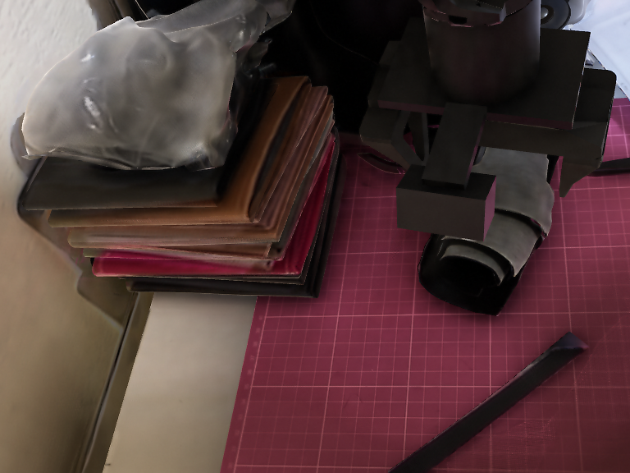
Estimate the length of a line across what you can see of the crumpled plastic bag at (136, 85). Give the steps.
Physical size ~ 12.4 cm
Opposite edges: (36, 85), (256, 85)
Apparent size = 256 - 36 = 220 px
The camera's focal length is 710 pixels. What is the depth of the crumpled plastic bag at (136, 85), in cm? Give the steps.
Depth = focal length * physical size / apparent size = 710 * 12.4 / 220 = 40.0 cm
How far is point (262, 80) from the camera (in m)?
0.455
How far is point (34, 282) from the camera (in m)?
0.452
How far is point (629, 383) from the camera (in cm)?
41.9
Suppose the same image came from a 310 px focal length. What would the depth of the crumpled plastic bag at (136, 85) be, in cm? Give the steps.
Depth = focal length * physical size / apparent size = 310 * 12.4 / 220 = 17.5 cm
